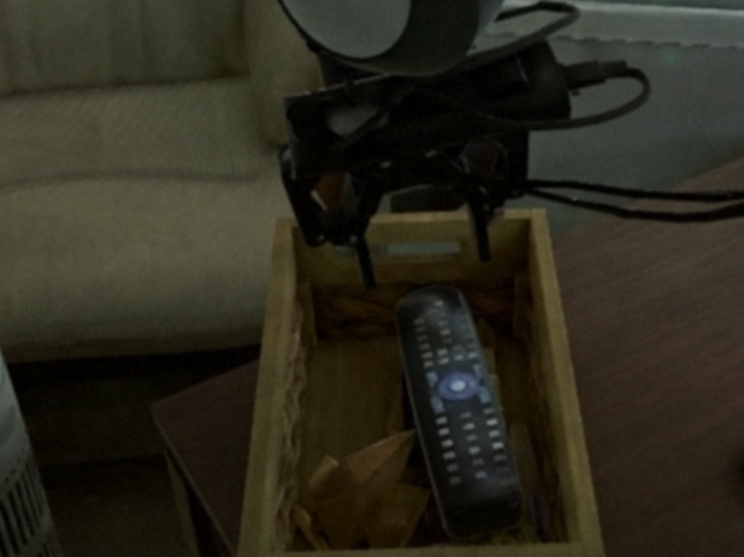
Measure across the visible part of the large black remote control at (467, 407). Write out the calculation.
Real size ≈ 5.4 cm
Endpoints: (415, 422), (497, 400)
Size in the image = √((497 − 415)² + (422 − 400)²) = 85 px
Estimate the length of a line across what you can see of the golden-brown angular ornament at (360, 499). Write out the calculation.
Real size ≈ 6.7 cm
Endpoints: (309, 512), (413, 486)
Size in the image = √((413 − 309)² + (512 − 486)²) = 107 px
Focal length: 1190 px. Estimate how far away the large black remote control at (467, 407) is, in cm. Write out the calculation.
Distance from the camera = focal length × real size ÷ size in the image = 1190 × 5.4 ÷ 85 = 75.6 cm
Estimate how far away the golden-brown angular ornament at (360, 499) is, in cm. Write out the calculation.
Distance from the camera = focal length × real size ÷ size in the image = 1190 × 6.7 ÷ 107 = 74.5 cm
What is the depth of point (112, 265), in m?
1.166
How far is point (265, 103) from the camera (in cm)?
130.1
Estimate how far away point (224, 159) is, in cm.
133.6
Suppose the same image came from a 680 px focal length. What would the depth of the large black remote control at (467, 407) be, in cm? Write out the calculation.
Distance from the camera = focal length × real size ÷ size in the image = 680 × 5.4 ÷ 85 = 43.2 cm
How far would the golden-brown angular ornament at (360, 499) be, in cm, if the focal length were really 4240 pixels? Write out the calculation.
Distance from the camera = focal length × real size ÷ size in the image = 4240 × 6.7 ÷ 107 = 265.5 cm
